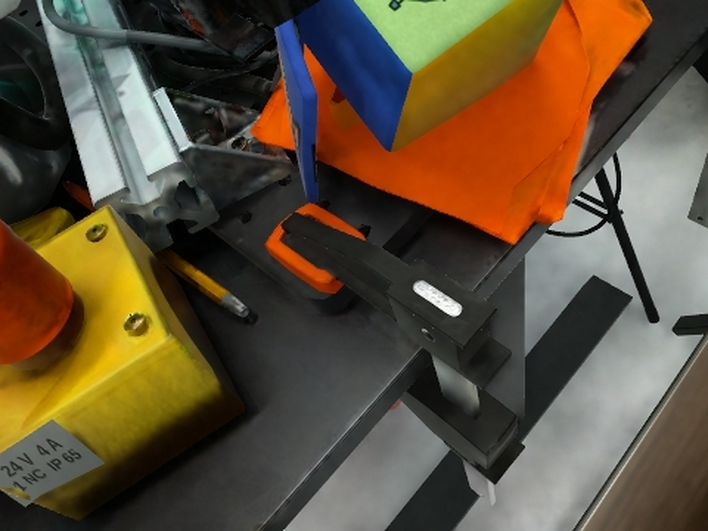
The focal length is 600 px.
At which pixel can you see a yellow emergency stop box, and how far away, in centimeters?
(109, 351), 19.3 centimeters

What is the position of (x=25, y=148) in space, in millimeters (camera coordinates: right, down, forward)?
(-159, -57, 295)

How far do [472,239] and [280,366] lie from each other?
0.09 metres

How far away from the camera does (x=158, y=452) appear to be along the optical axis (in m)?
0.22

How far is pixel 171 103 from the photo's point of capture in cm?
26.8

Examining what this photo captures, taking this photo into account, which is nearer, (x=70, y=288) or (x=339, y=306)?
(x=70, y=288)

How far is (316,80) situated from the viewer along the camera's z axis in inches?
11.12

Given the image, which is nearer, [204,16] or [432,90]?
[204,16]

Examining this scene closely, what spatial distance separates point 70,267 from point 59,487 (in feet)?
0.25

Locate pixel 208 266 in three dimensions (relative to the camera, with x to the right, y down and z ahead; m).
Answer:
(-0.066, 0.000, 0.274)

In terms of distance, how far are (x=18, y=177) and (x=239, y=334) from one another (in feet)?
0.47

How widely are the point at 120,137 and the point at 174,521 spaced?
166 mm

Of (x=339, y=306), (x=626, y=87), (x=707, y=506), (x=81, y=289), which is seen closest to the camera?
(x=707, y=506)

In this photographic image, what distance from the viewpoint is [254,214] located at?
268mm

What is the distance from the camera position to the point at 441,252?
248 mm

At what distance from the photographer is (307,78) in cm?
19.3

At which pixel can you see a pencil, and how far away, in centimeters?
[233, 306], 25.0 centimeters

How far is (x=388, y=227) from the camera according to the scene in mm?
247

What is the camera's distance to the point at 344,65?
225 millimetres

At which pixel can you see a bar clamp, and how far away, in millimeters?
[401,295], 190 millimeters
